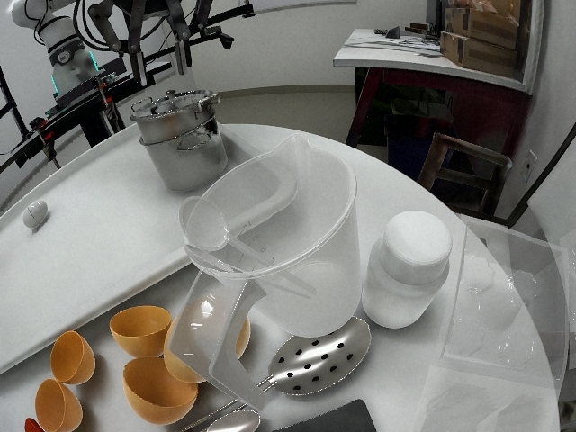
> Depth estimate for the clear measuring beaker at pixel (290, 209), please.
15.7cm
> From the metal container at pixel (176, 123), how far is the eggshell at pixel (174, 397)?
23.2cm
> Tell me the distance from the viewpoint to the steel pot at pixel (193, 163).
25.4cm
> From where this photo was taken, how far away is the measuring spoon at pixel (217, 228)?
12.6cm
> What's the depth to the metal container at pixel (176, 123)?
22.0cm
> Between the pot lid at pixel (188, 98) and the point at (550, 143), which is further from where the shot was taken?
the point at (550, 143)
